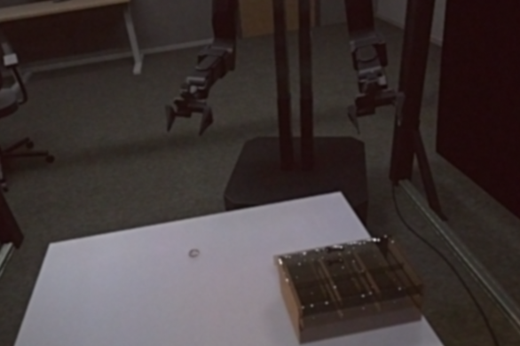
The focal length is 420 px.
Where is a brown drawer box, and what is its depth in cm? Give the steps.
Pixel: (382, 267)
Edge pixels: (283, 300), (420, 273)
Size in pixels = √((420 - 283)² + (300 - 273)²) = 140 px
Real size ≈ 25.0 cm
Distance from the camera = focal length × real size / size in pixels = 420 × 25.0 / 140 = 75.0 cm
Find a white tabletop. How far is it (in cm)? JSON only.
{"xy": [134, 314], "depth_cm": 88.4}
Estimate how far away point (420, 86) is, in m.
1.840
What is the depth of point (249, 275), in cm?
93.5
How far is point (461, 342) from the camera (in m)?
1.370
